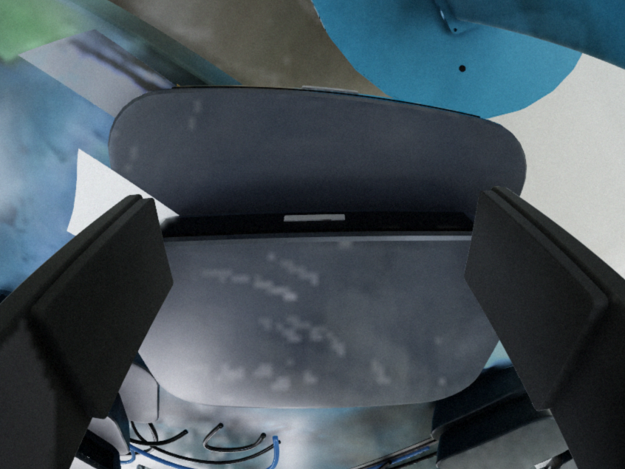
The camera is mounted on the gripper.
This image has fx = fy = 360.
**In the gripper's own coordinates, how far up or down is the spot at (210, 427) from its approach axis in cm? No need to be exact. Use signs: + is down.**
+28

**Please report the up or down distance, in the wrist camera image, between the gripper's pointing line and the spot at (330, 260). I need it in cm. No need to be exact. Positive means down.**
+2

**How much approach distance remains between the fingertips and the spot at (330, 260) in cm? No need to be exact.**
3

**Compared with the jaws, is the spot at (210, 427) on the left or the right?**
left

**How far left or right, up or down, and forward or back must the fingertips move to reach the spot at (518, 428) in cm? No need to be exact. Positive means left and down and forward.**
-15, +18, +6

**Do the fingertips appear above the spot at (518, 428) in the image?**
yes

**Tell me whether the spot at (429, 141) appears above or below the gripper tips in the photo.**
above

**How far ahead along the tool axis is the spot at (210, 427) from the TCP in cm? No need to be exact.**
13

